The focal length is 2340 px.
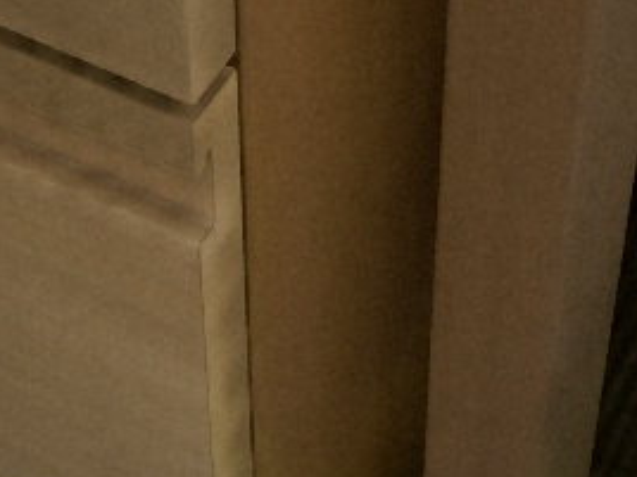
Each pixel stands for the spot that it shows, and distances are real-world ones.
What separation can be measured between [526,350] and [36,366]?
139 millimetres

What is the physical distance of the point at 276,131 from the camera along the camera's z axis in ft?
1.805

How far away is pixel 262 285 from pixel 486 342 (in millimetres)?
102

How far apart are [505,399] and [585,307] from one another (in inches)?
1.42

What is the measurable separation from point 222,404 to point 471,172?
0.090 m

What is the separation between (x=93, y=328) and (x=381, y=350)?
0.147m

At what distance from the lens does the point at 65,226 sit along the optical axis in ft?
1.824

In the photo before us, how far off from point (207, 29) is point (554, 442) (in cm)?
26.2

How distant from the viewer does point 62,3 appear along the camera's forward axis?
1.614ft

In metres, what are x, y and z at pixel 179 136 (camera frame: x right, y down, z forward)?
(-0.030, -0.022, 0.505)

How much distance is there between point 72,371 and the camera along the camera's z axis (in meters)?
0.606

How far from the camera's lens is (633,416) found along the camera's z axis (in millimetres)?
898

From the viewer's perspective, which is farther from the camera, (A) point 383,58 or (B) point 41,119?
(A) point 383,58

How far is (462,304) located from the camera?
25.82 inches

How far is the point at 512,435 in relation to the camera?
69.2 cm

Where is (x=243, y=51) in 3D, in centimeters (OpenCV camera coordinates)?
(-1.6, -4.1, 51.1)

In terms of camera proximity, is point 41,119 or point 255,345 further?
point 255,345

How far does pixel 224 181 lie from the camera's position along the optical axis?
53.0 centimetres

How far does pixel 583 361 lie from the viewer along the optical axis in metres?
0.703

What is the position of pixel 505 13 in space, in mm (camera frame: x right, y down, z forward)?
(45, -54, 561)
